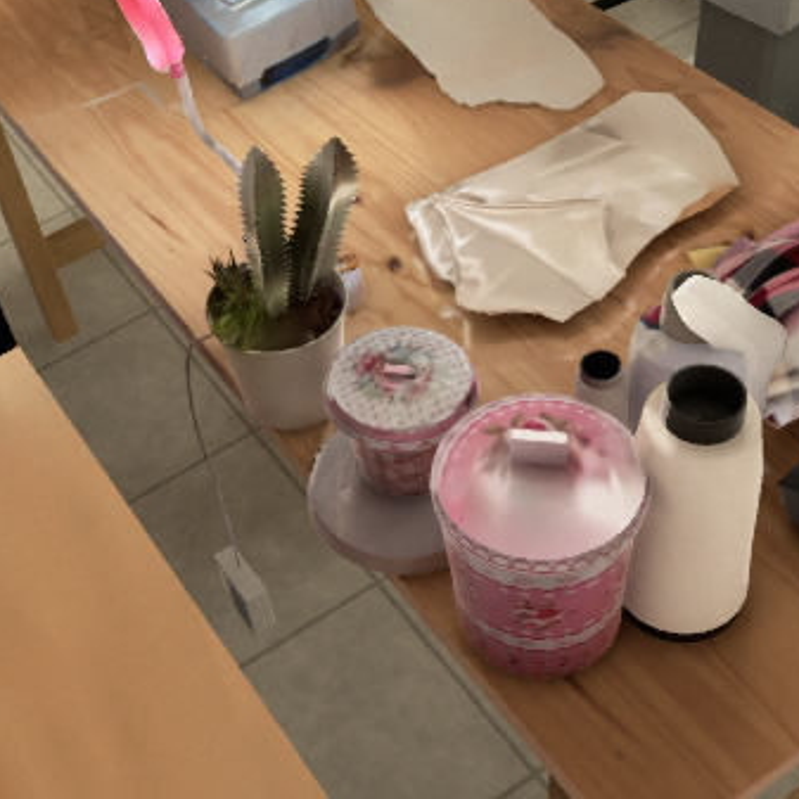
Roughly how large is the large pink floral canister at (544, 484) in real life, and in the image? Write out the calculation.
Actual span ≈ 13.9 cm
Opposite edges: (429, 484), (649, 484)
Span in pixels = 649 - 429 = 220 px
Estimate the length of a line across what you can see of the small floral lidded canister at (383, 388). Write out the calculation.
Actual span ≈ 11.7 cm
Opposite edges: (322, 388), (478, 388)
Span in pixels = 478 - 322 = 156 px
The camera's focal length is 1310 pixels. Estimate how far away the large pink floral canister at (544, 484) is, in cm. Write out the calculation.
Distance from the camera = focal length * actual span / span in pixels = 1310 * 13.9 / 220 = 82.8 cm
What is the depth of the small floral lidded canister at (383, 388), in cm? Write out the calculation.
Distance from the camera = focal length * actual span / span in pixels = 1310 * 11.7 / 156 = 98.2 cm
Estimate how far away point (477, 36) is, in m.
1.468
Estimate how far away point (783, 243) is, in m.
1.105
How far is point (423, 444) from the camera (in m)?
0.963
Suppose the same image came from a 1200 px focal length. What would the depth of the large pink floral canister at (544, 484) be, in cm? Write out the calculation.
Distance from the camera = focal length * actual span / span in pixels = 1200 * 13.9 / 220 = 75.8 cm
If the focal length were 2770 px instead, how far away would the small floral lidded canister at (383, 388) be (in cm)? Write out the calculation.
Distance from the camera = focal length * actual span / span in pixels = 2770 * 11.7 / 156 = 207.7 cm
